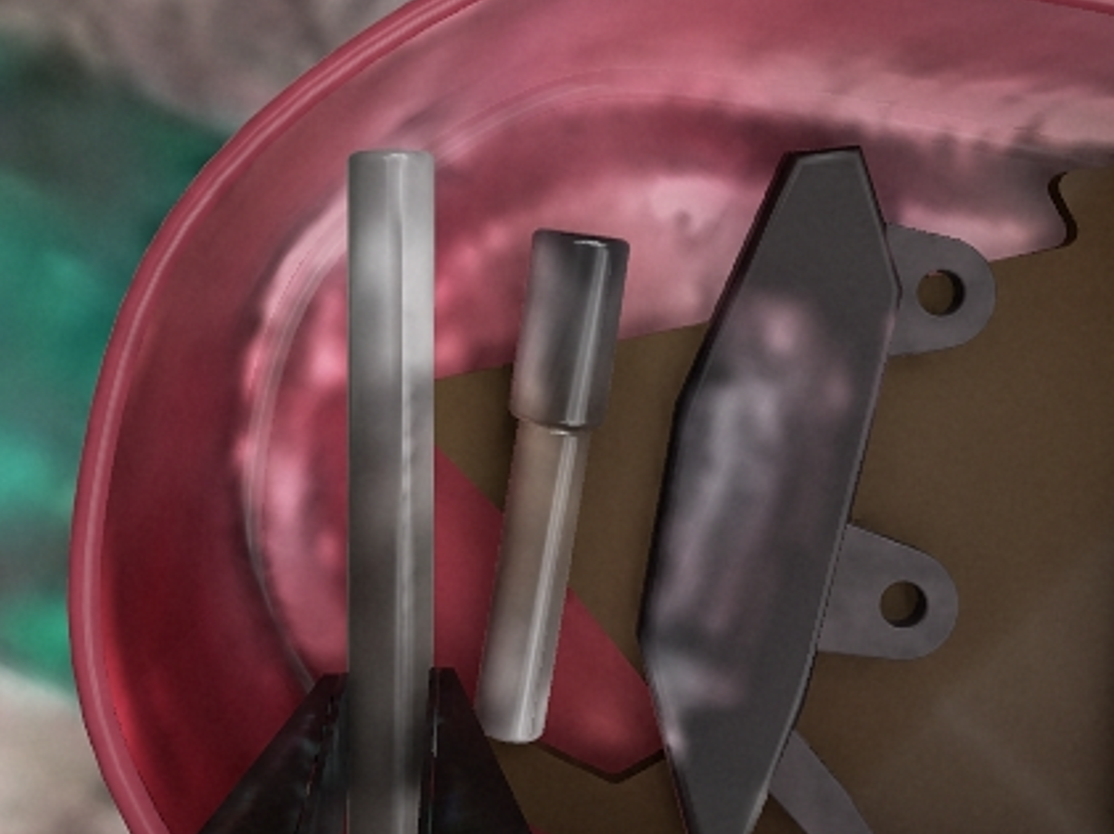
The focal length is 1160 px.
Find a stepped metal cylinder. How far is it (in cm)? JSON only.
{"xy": [572, 260], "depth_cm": 13.6}
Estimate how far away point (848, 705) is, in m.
0.15
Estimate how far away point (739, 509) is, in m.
0.14
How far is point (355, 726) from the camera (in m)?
0.09
